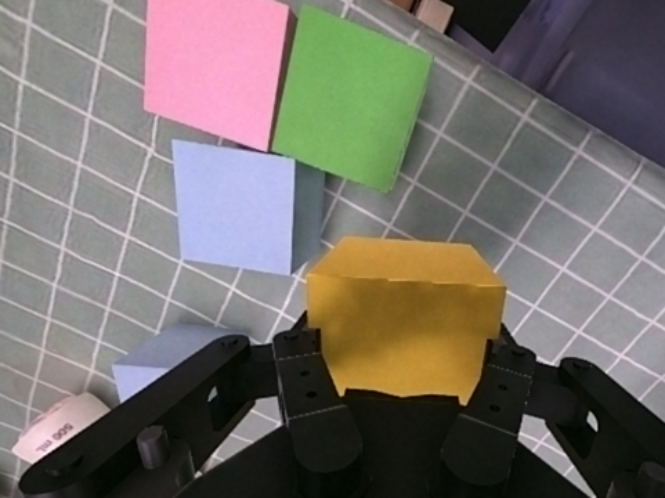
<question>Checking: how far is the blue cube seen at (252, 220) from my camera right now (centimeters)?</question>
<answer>Estimated at 21.2 cm.</answer>
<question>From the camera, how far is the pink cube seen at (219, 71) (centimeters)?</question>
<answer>20.0 cm from the camera.</answer>
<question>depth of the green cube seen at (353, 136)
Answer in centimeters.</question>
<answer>The depth is 18.9 cm.</answer>
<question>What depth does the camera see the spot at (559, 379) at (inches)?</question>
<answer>Approximately 3.4 in.</answer>
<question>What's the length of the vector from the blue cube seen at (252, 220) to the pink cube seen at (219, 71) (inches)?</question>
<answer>Close to 3.0 in.</answer>
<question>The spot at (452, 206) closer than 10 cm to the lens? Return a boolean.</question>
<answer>False</answer>
